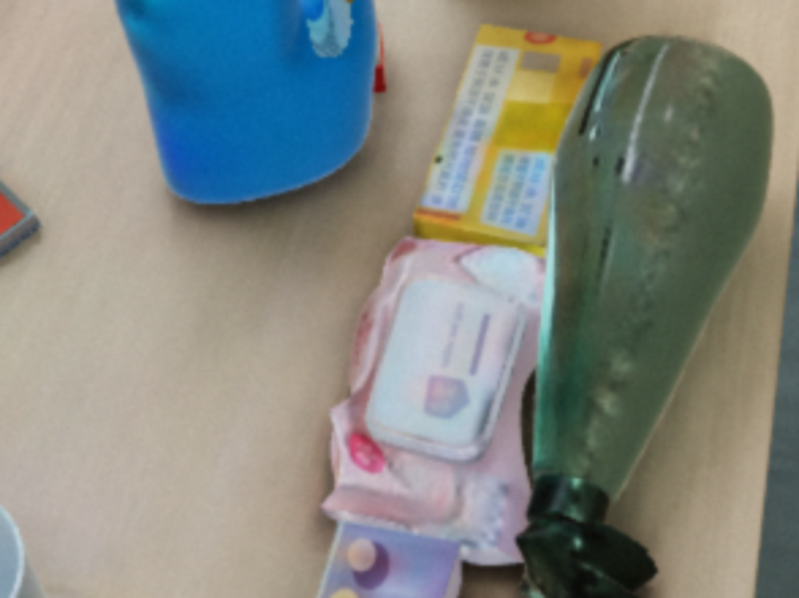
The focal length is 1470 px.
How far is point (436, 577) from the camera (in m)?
0.637
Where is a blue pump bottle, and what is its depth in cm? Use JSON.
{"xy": [235, 47], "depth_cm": 73.1}
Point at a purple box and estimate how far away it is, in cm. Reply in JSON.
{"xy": [414, 577], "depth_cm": 63.8}
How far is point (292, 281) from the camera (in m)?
0.801
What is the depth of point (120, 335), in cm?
79.5
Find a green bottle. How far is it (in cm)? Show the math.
Pixel: (661, 243)
Edges: (567, 475), (702, 41)
Size in the image = √((702 − 567)² + (475 − 41)²) = 455 px
True size ≈ 22.5 cm
Distance from the camera = focal length × true size / size in the image = 1470 × 22.5 / 455 = 72.7 cm
